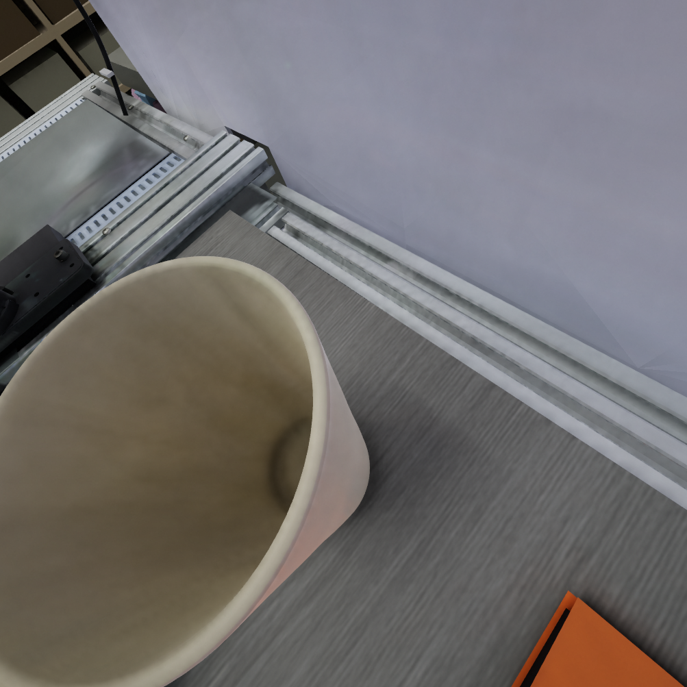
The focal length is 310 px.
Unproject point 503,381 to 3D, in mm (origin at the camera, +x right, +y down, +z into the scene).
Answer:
(94, 22, 184)

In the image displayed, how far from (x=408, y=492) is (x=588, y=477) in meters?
0.084

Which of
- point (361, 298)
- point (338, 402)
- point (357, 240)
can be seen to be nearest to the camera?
point (338, 402)

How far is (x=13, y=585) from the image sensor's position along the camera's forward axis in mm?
64

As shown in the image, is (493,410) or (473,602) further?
(493,410)

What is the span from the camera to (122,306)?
0.090 m

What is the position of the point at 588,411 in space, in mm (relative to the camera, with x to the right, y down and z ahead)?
(135, 37, 173)

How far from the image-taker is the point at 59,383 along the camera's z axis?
87 millimetres

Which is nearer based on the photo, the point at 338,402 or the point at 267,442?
the point at 338,402

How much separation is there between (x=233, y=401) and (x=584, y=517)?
0.550 feet

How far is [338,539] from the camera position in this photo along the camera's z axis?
0.161 meters

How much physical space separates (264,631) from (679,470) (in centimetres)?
21.8

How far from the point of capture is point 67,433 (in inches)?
3.51

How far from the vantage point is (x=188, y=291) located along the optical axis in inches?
3.62

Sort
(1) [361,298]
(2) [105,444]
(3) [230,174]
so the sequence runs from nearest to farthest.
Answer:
(2) [105,444] → (1) [361,298] → (3) [230,174]

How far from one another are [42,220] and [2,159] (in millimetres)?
287

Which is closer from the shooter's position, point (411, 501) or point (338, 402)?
point (338, 402)

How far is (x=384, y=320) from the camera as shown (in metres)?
0.210

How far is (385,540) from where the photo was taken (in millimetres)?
156

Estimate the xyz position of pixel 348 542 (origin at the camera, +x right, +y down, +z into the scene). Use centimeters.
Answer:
(0.3, 10.1, 16.0)

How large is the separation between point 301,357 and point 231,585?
6.7 cm

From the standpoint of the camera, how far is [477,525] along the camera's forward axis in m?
0.150

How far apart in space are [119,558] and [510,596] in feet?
0.499
